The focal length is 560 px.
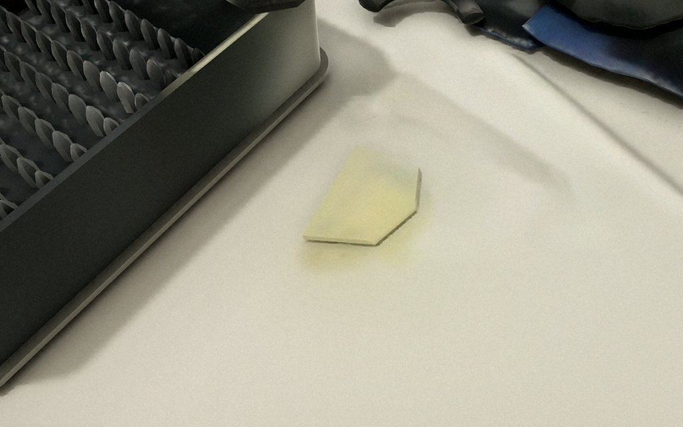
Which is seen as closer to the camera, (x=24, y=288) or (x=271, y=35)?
(x=24, y=288)

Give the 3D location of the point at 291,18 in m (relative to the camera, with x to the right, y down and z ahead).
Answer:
(-0.017, -0.066, 0.188)

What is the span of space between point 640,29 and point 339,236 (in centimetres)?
14.4

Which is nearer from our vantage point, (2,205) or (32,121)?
(2,205)

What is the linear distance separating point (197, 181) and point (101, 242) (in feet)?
0.126

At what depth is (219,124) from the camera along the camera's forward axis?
0.186 m

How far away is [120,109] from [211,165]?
0.115ft

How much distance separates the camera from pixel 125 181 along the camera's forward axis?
16.3 cm

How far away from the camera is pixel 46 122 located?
0.520ft

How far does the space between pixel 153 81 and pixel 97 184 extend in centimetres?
3.8

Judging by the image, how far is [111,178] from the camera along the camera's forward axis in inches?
6.21

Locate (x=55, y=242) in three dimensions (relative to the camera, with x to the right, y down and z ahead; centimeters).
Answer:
(-7.8, 0.8, 15.3)

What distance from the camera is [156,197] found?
0.585ft

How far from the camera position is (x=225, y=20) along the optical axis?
21.1cm

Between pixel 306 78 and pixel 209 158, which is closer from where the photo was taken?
pixel 209 158

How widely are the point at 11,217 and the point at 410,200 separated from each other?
0.384ft

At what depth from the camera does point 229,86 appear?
0.591 feet

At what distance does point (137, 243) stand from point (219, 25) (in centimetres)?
8.7

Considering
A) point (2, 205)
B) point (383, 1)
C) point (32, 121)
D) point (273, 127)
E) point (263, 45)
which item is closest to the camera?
point (2, 205)

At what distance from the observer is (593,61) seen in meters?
0.214

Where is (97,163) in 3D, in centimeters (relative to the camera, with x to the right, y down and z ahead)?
(-6.6, -1.4, 15.1)

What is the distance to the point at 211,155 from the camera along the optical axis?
0.627 ft

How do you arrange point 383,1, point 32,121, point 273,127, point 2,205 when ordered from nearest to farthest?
point 2,205 → point 32,121 → point 273,127 → point 383,1
